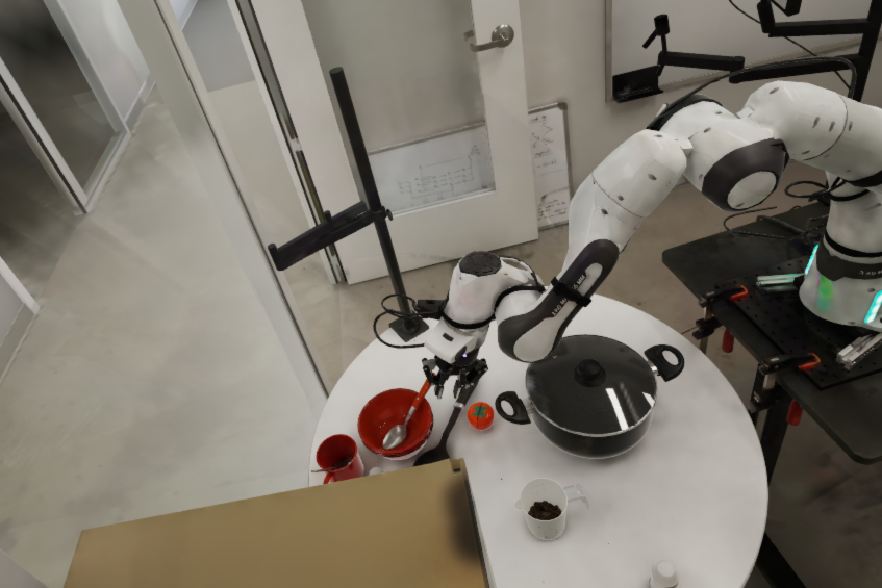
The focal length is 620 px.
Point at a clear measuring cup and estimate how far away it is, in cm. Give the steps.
Location: (544, 489)
Edges: (527, 524), (570, 483)
Span in pixels = sqrt((570 - 527)^2 + (524 - 483)^2) = 59 px
True span ≈ 10.8 cm
Distance from the camera = focal length * true span / span in pixels = 620 * 10.8 / 59 = 113.5 cm
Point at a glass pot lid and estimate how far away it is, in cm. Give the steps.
Location: (621, 390)
Edges: (525, 385), (656, 385)
Span in pixels = 656 - 525 = 131 px
True span ≈ 24.4 cm
Distance from the camera = focal length * true span / span in pixels = 620 * 24.4 / 131 = 115.5 cm
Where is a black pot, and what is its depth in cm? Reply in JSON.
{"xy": [585, 442], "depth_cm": 116.7}
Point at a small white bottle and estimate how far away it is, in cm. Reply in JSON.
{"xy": [662, 583], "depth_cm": 99.2}
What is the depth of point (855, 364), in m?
1.15
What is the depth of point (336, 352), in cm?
262.9
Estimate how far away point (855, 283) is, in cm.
113.0
